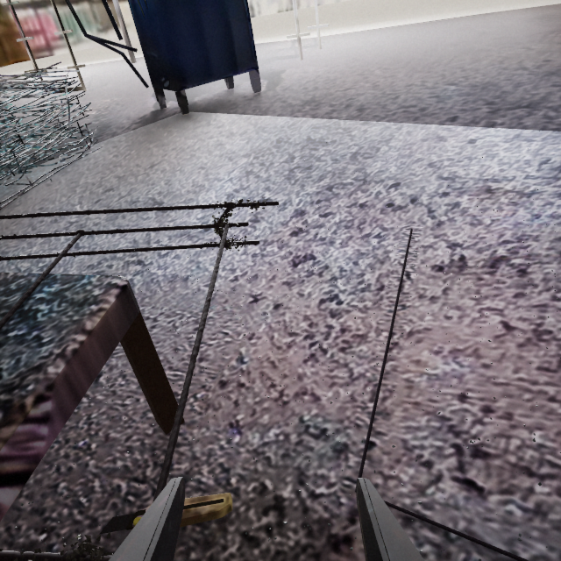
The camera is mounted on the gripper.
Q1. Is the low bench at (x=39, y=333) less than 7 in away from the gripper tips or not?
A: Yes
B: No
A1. B: No

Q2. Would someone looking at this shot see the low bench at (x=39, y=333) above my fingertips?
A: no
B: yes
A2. B: yes

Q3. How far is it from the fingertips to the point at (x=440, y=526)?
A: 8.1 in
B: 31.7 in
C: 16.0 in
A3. C: 16.0 in

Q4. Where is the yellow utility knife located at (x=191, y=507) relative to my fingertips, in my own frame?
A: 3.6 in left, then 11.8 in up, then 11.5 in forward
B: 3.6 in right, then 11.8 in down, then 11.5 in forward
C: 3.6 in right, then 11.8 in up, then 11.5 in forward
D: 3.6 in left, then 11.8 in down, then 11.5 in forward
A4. D: 3.6 in left, then 11.8 in down, then 11.5 in forward

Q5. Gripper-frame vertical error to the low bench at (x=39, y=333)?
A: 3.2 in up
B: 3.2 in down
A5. B: 3.2 in down

